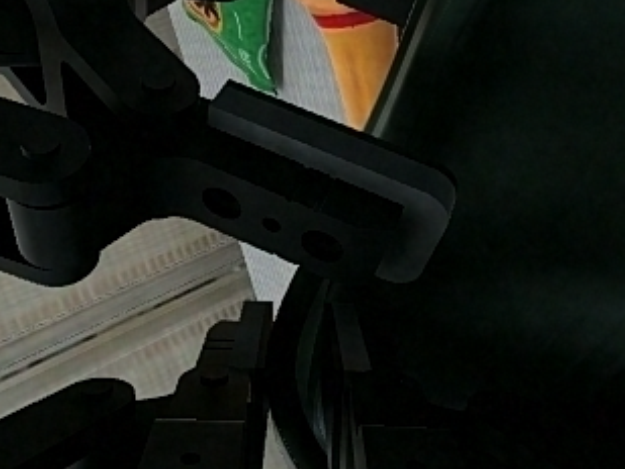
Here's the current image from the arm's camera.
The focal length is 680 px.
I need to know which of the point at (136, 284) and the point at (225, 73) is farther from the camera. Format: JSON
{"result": "point at (136, 284)"}
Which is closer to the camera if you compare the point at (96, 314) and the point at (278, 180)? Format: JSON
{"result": "point at (278, 180)"}
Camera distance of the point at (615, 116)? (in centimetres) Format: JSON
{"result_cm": 11.9}
